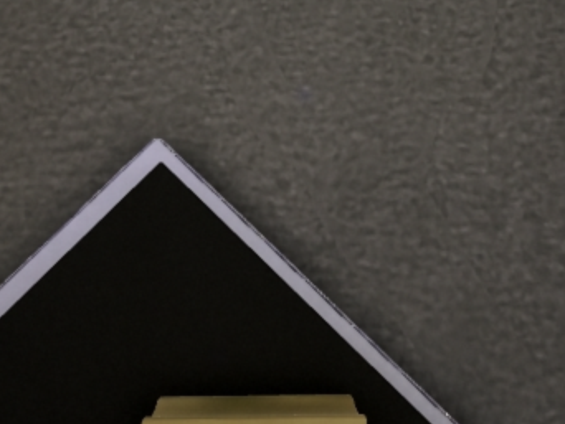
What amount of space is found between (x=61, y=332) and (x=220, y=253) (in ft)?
0.16

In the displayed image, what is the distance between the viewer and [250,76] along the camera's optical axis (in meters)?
0.14

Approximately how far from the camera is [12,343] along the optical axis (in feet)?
0.40

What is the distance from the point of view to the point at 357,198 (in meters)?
0.14

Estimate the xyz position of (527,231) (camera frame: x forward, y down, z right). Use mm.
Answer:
(142, 5, 76)

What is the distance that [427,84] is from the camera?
147 mm

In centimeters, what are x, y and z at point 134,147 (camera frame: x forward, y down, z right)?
(14.0, -2.2, -4.9)

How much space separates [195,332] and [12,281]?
55 mm

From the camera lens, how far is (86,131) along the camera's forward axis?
0.14 metres

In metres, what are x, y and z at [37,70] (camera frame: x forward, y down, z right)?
(0.140, -0.048, -0.083)

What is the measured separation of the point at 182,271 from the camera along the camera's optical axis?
4.98 inches

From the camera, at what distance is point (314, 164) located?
142 mm

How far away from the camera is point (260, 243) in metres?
0.13

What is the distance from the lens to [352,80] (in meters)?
0.15

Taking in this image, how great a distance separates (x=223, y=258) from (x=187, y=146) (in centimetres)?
4.0

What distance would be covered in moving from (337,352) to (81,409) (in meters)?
0.07
